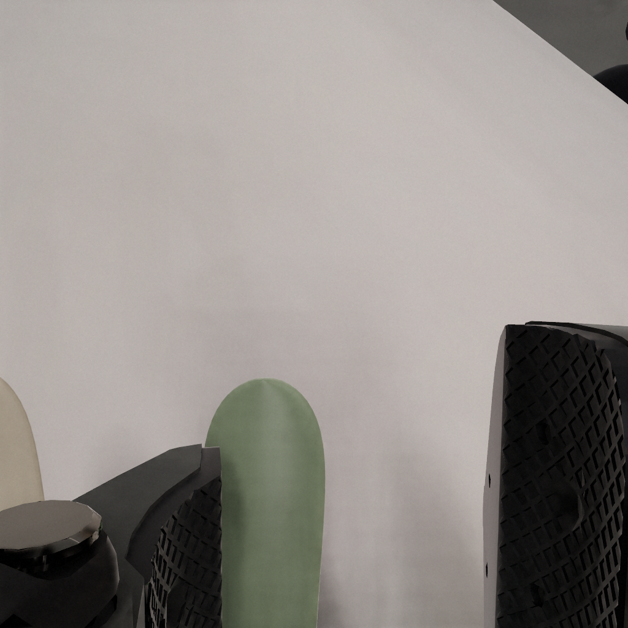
Input: From the gripper's perspective, how far above or below its aim is the point at (209, 235)?
Output: up: 1.6 inches
Input: Is the point at (260, 229) located on the left relative to the gripper in this image? Answer yes or no.
Output: yes
Input: How far in the gripper's pointing direction does the point at (260, 229) lie beyond the fingertips?
Output: about 5.6 inches
Input: In the tool frame, what's the up-or-down component of the offset to the point at (260, 229) from the tool axis?
Output: up: 1.7 inches
Input: With 4 inches more along my pointing direction, would I still be short of the point at (252, 54)? Answer yes or no.
Output: yes
Input: My camera shows the point at (252, 54); should I move up or down in this frame to point straight at it?
Output: up
